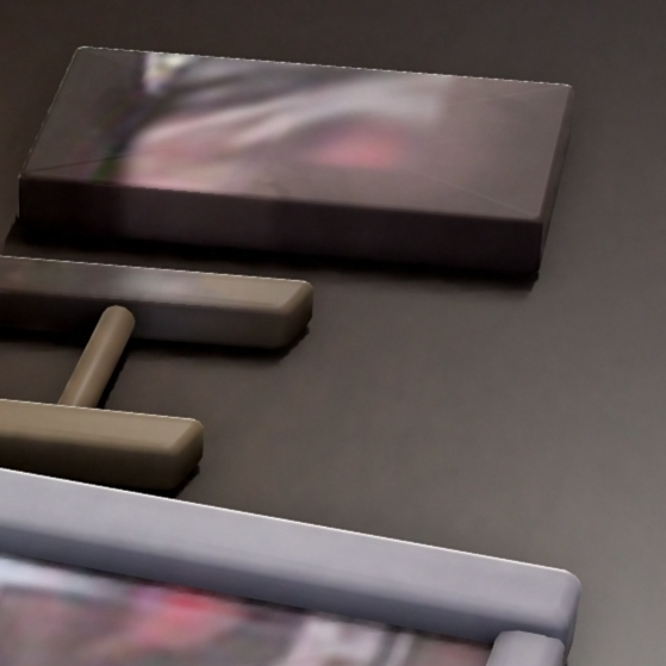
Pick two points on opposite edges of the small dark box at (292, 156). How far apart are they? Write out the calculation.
Physical size ≈ 11.1 cm
Opposite edges: (38, 134), (559, 180)
Apparent size = √((559 - 38)² + (180 - 134)²) = 523 px
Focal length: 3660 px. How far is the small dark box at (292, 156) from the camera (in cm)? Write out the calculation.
Depth = focal length · physical size / apparent size = 3660 · 11.1 / 523 = 77.7 cm
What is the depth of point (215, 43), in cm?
84.2
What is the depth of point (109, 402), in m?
0.728
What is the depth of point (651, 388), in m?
0.725
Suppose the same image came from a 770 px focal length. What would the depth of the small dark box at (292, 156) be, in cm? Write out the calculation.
Depth = focal length · physical size / apparent size = 770 · 11.1 / 523 = 16.3 cm
